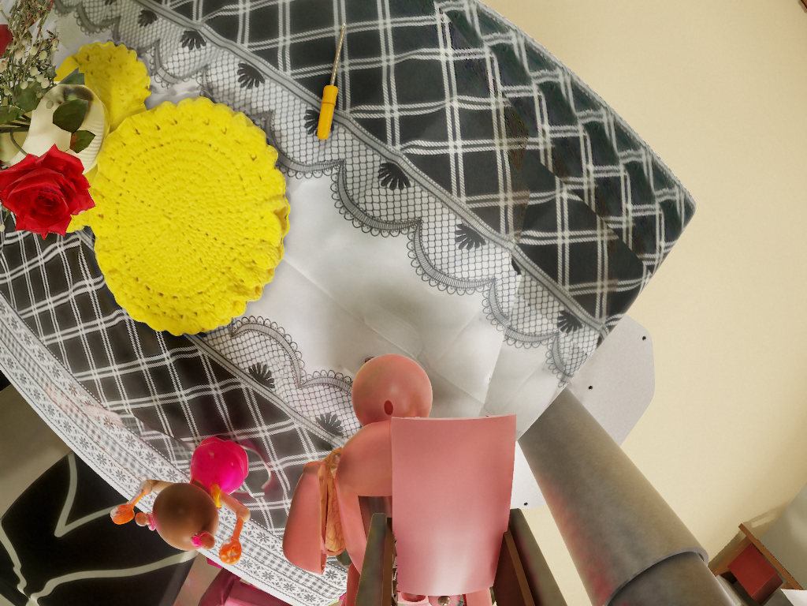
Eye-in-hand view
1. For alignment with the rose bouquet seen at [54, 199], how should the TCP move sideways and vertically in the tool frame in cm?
Move 32.1 cm left and 13.2 cm up.
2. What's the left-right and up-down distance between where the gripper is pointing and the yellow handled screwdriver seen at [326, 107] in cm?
Slide 9.2 cm left and 21.9 cm up.
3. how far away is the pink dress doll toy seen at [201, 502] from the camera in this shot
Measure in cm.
Somewhere near 35.2 cm.
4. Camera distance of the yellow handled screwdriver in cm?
Estimated at 38.0 cm.
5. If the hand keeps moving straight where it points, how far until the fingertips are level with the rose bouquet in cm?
Close to 17.9 cm.
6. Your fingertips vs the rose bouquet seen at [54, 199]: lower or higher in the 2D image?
In the 2D image, the fingertips appear lower than the rose bouquet seen at [54, 199].
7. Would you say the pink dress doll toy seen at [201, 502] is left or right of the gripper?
Left, as far as I can tell.
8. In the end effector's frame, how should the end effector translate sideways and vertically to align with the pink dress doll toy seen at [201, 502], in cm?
Move 22.5 cm left and 18.2 cm down.
